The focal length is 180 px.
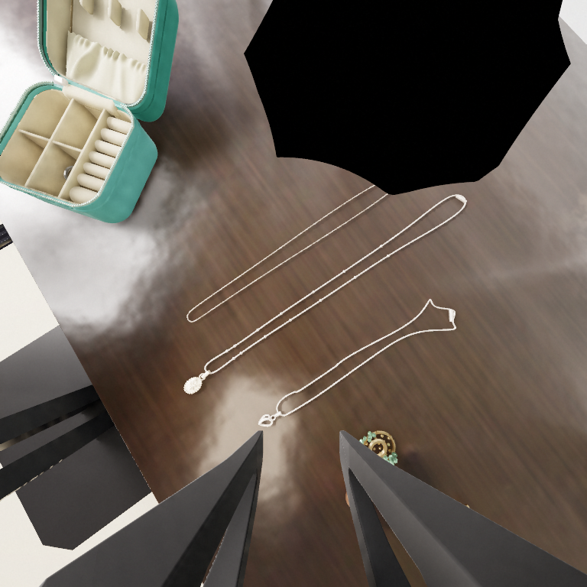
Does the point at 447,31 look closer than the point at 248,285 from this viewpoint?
Yes

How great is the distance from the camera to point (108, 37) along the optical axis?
5.83 inches

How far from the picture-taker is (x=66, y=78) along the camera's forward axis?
0.147 metres

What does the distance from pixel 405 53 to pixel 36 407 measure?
810 mm

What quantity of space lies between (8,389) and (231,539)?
102.7 cm

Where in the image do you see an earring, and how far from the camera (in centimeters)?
(390, 459), 14.3 centimeters

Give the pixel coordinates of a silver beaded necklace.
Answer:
(189, 385)

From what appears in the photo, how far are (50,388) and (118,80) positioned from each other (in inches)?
34.94

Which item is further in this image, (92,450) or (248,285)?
(92,450)

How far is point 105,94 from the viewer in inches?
5.77

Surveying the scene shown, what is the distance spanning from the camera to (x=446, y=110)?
0.013 metres

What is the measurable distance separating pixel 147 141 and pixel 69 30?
0.335 ft

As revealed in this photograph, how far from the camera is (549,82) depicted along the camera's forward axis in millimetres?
9

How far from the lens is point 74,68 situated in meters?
0.146

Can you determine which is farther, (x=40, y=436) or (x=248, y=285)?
(x=40, y=436)

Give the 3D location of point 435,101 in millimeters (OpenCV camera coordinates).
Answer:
(10, -13, 12)

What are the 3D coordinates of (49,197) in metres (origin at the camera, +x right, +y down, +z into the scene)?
(-0.185, -0.073, 0.135)

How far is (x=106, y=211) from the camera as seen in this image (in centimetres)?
14.9

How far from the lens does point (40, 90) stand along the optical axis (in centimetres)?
14.8
